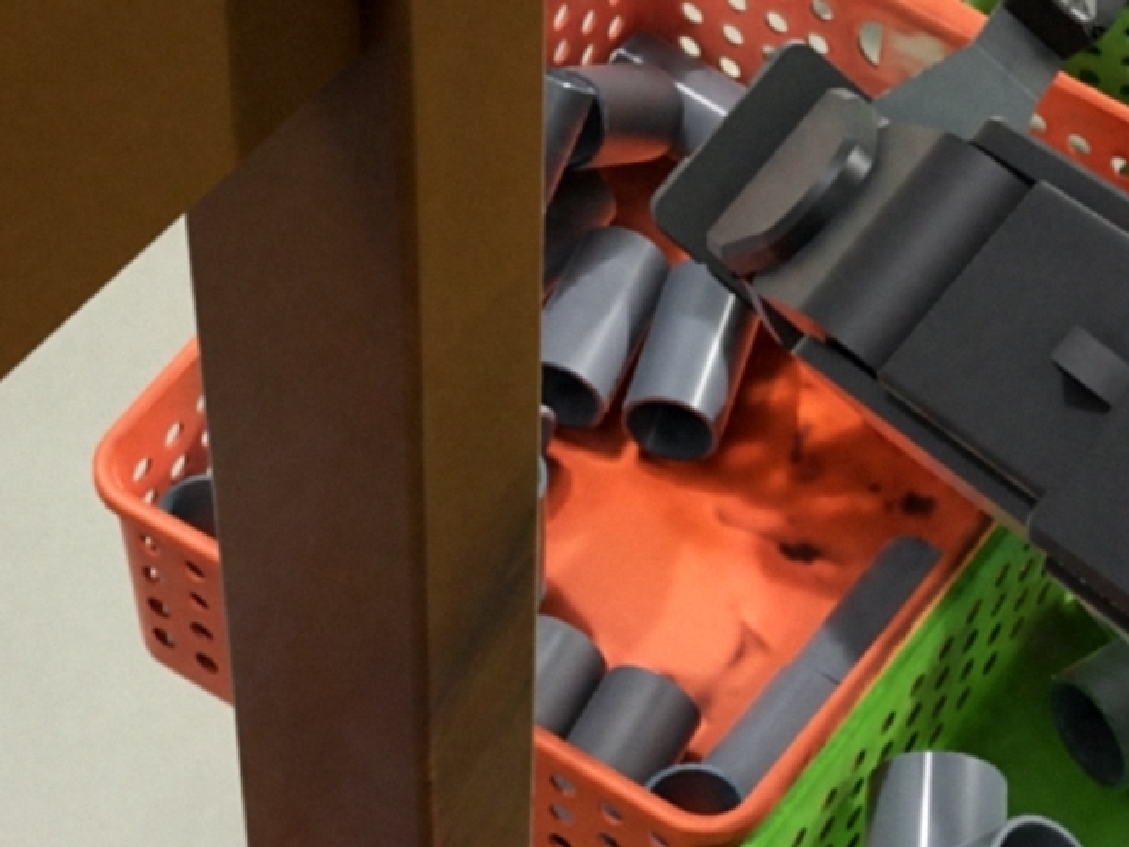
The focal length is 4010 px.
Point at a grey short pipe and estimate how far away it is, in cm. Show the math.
Position in the image: (694, 354)
Endpoints: (643, 346), (739, 379)
Apparent size = √((739 - 643)² + (379 - 346)²) = 102 px
Real size ≈ 3.0 cm
Distance = focal length · real size / apparent size = 4010 · 3.0 / 102 = 117.9 cm
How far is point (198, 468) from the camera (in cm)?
115.0
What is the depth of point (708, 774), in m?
1.087
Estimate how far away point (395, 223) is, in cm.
58.6
